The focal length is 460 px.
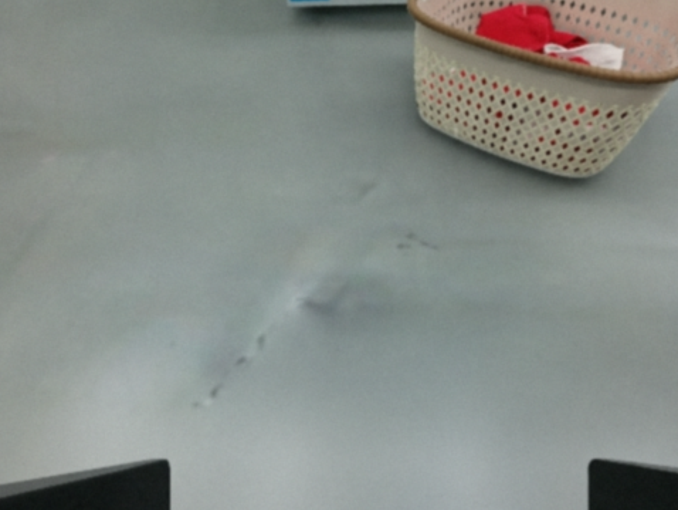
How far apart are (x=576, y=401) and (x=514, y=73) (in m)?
0.310

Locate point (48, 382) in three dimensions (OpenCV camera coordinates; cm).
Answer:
(-25.8, 11.3, 41.1)

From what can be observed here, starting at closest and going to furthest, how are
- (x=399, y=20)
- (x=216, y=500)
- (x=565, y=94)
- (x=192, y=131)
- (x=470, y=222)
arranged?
1. (x=216, y=500)
2. (x=565, y=94)
3. (x=470, y=222)
4. (x=192, y=131)
5. (x=399, y=20)

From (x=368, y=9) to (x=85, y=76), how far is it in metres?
0.482

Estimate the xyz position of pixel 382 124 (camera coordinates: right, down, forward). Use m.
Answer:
(0.058, -0.176, 0.604)

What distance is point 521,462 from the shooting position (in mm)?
361

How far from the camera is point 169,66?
2.320ft

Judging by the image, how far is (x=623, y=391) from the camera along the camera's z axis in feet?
1.276

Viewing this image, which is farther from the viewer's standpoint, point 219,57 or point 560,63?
point 219,57

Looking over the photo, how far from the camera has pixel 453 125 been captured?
0.553 meters

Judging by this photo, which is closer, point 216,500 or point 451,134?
point 216,500

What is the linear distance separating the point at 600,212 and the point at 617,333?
14.8 centimetres

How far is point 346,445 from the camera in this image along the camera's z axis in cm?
37.2

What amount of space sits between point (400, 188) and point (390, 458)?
29.3 centimetres

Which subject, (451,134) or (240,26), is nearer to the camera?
(451,134)

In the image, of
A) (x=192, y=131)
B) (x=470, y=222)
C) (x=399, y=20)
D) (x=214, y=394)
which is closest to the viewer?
(x=214, y=394)

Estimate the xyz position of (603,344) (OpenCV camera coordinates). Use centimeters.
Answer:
(23.6, 7.9, 41.3)

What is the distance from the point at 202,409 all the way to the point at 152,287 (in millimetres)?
143

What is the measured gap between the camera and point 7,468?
0.372 metres

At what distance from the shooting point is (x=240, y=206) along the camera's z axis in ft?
1.728

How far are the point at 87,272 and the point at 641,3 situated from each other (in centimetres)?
69.5

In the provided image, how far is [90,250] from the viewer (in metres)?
0.497

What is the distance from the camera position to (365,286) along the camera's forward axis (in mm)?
458
